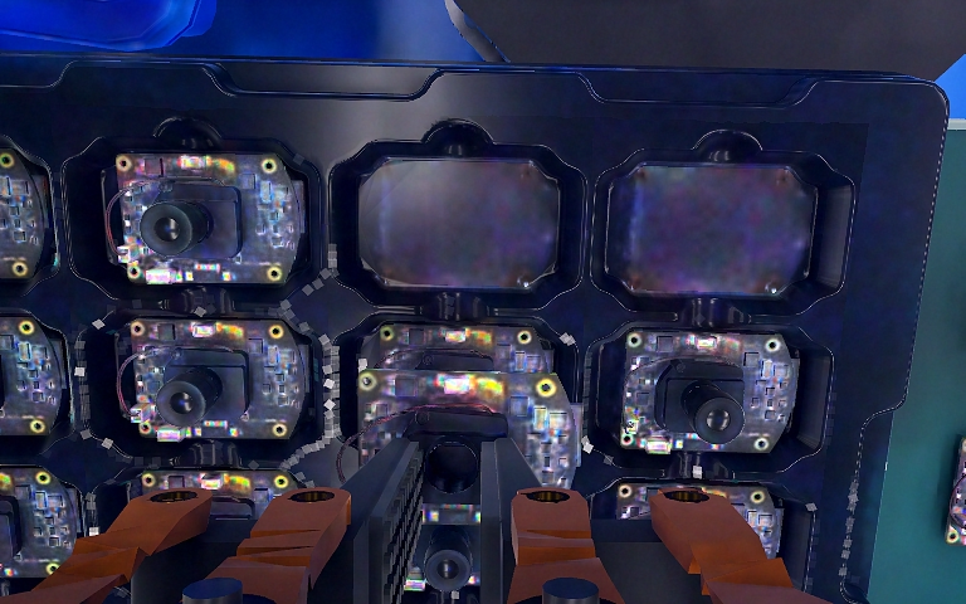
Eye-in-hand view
So if I just push forward from here, do I pass within 0.03 m of the circuit board located at x=657, y=413?

No

please estimate depth for the circuit board located at x=657, y=413

0.225 m

